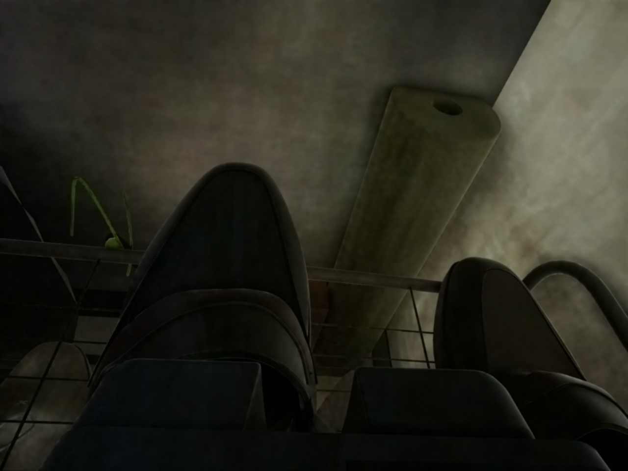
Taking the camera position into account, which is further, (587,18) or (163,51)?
(163,51)

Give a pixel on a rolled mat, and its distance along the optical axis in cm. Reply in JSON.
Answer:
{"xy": [431, 165], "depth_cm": 45.4}

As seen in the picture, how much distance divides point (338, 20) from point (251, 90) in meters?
0.13

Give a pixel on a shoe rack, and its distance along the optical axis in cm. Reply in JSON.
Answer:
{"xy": [64, 248], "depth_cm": 32.8}

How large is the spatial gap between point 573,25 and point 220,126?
419mm

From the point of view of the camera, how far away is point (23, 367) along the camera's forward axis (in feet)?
1.31

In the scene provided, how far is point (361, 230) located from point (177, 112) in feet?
1.00

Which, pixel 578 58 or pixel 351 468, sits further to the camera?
pixel 578 58

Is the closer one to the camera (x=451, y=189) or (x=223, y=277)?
(x=223, y=277)

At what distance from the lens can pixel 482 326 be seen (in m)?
0.29

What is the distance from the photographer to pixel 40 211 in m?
0.62

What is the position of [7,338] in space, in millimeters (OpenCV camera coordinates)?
(-218, 73, 273)

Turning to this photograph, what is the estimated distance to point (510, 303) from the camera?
31.1 cm

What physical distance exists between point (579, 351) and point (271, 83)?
17.17 inches

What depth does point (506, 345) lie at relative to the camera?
282 mm

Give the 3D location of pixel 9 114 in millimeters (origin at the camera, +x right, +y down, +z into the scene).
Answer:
(-396, -157, 499)

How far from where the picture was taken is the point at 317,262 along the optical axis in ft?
2.45

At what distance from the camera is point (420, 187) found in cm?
47.9

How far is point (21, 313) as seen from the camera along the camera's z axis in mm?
566
